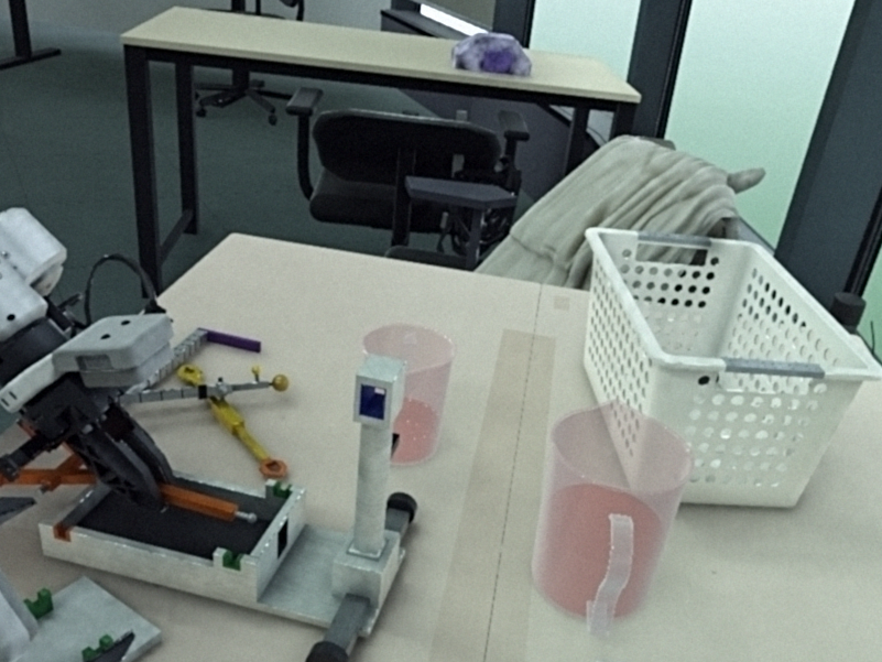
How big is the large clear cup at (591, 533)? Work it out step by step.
Physical span: about 14.5 cm
Opposite edges: (563, 611), (637, 409)
Apparent span = sqrt((637 - 563)^2 + (611 - 409)^2) = 215 px
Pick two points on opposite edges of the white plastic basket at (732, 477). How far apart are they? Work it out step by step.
Physical span: about 28.8 cm
Opposite edges: (585, 236), (814, 468)
Apparent span = sqrt((814 - 585)^2 + (468 - 236)^2) = 326 px
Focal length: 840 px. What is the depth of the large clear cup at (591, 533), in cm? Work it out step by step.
Distance = focal length * physical span / apparent span = 840 * 14.5 / 215 = 56.7 cm
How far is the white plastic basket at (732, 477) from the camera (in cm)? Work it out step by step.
Distance = focal length * physical span / apparent span = 840 * 28.8 / 326 = 74.2 cm
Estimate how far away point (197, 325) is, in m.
0.85
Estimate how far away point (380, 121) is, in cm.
191.0
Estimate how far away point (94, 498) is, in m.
0.58
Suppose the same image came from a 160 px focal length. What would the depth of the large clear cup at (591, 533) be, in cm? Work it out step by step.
Distance = focal length * physical span / apparent span = 160 * 14.5 / 215 = 10.8 cm
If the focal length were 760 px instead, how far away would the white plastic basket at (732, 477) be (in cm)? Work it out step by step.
Distance = focal length * physical span / apparent span = 760 * 28.8 / 326 = 67.1 cm
